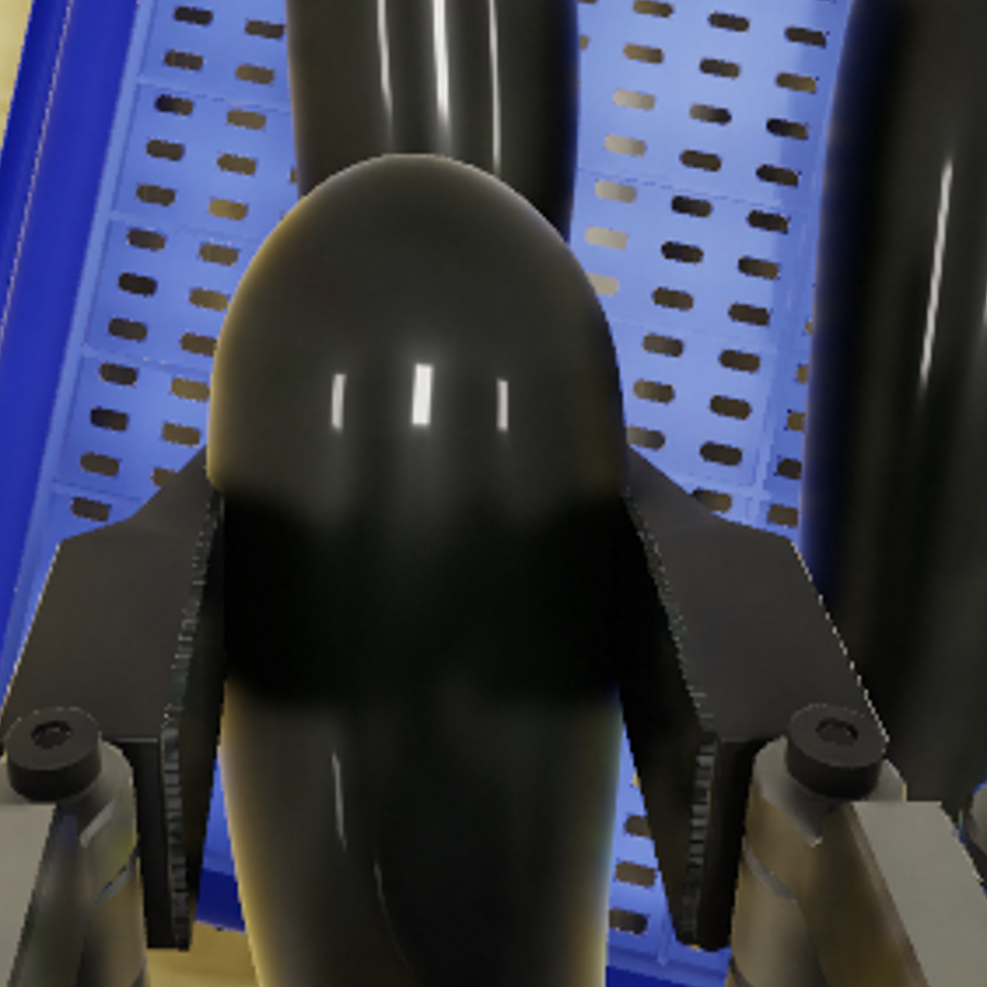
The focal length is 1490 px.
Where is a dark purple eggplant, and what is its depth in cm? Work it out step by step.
Position in the image: (435, 365)
Edge pixels: (224, 572), (618, 572)
Apparent size = 618 - 224 = 394 px
Physical size ≈ 3.6 cm
Distance = focal length * physical size / apparent size = 1490 * 3.6 / 394 = 13.6 cm
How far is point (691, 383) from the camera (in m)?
0.231
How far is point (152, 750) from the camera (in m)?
0.105
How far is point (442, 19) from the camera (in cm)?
18.9
